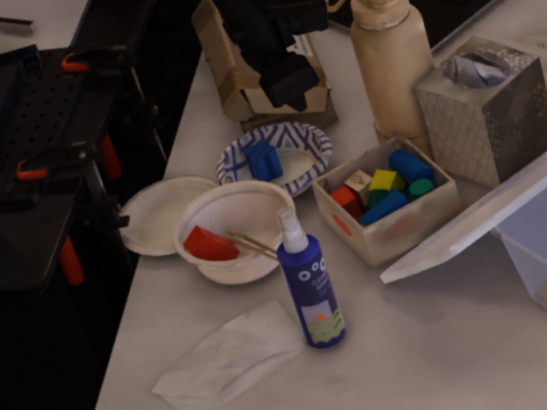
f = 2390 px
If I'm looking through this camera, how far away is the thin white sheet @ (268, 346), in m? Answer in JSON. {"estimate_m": 2.80}
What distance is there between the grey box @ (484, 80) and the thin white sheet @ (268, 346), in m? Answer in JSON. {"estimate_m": 0.45}
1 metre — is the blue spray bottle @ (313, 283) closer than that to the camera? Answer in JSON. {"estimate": false}
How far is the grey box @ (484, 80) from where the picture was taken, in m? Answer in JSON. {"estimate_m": 2.96}
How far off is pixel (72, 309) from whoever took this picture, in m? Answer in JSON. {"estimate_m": 4.16}
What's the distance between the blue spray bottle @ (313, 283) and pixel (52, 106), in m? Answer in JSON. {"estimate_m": 0.49}
